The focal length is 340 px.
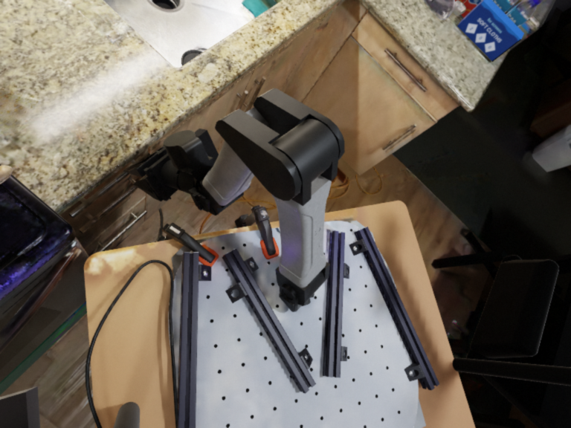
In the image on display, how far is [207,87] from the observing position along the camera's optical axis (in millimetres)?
794

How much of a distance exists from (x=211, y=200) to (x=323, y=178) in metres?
0.233

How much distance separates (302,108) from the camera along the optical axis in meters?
0.403

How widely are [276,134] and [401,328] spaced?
0.515m

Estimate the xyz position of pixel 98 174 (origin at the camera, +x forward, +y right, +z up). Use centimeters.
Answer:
(64.7, -35.1, 7.5)

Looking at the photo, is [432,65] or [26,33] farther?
[432,65]

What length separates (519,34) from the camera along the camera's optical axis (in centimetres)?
120.8

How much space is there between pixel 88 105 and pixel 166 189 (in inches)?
8.62

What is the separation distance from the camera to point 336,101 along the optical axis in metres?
1.537

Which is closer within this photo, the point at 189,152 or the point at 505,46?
the point at 189,152

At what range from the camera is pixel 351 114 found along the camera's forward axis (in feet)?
5.048

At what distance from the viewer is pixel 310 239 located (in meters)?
0.470

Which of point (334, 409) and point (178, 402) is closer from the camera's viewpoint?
point (178, 402)

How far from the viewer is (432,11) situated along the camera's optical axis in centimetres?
124.4

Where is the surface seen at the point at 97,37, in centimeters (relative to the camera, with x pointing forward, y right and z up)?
(72.8, -39.7, 37.4)

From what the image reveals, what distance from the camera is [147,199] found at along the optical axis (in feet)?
3.731

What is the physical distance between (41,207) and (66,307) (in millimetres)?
508
